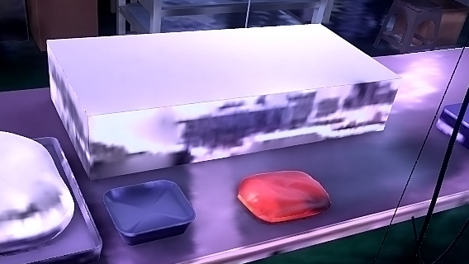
> Estimate how far from the lens the white carton near <201, 82> is.
[A] 35 cm
[B] 77 cm
[B]
> Estimate how far from the lens the shallow tub near <174, 213> is.
[A] 33 cm
[B] 65 cm
[B]
> the shallow tub near <174, 213>, width
[A] 37 cm
[B] 70 cm
[C] 19 cm
[D] 10 cm
[D]
> The white carton near <201, 82>: how long?
[A] 299 cm
[B] 54 cm
[C] 96 cm
[D] 169 cm
[B]
